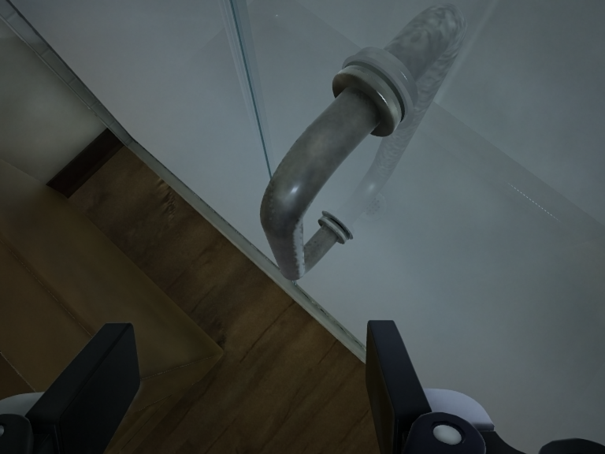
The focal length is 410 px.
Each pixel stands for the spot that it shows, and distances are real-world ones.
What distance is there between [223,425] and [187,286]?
42.7 centimetres

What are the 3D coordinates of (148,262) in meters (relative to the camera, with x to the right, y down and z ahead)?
(-0.498, 0.116, 1.321)

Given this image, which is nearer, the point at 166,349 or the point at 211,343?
the point at 166,349

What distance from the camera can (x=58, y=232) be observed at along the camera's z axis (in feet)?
2.77

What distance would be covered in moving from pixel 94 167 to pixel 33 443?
1.48 m

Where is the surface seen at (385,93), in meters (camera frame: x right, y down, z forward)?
(0.029, -0.047, 0.145)

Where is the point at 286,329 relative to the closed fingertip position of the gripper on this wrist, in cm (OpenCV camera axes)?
(-3.6, 28.5, 114.6)

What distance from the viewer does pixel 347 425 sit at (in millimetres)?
1199

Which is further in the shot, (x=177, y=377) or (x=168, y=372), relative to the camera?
(x=177, y=377)

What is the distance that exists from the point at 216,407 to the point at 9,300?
78.3cm

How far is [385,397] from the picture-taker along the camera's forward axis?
0.09 m

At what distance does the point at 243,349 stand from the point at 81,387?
1.23 meters

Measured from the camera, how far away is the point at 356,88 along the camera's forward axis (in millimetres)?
151

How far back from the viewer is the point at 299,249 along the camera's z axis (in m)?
0.22

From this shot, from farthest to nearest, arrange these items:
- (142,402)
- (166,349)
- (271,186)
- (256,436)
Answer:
(256,436) → (166,349) → (142,402) → (271,186)

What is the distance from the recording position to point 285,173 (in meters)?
0.15

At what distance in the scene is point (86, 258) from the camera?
84.1 centimetres

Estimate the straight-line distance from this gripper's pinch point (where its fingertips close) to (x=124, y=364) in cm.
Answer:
3.6

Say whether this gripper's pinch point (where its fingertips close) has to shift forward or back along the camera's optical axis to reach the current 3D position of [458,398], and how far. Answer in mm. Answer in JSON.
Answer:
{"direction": "back", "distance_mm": 37}

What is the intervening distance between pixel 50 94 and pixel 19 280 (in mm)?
682

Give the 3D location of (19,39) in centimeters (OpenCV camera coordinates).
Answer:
(-62.9, -41.5, 90.7)

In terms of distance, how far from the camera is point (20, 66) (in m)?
0.95

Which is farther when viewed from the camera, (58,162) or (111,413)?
(58,162)

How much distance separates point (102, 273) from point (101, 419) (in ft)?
2.71

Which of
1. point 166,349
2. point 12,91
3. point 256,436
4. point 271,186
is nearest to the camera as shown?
point 271,186

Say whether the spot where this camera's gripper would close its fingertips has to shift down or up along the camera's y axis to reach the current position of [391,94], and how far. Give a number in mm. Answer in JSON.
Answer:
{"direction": "up", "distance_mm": 81}

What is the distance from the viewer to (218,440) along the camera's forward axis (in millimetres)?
1191
